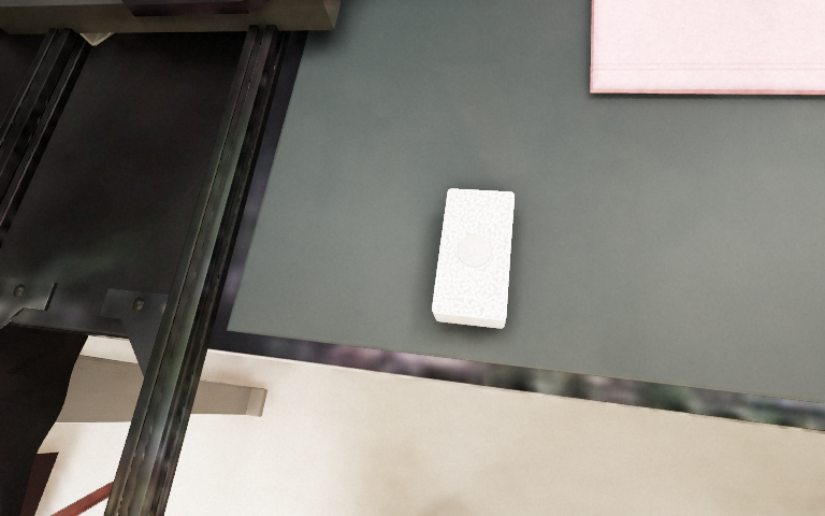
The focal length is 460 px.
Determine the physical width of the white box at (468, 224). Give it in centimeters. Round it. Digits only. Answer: 4
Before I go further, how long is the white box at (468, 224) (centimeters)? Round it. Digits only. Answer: 7
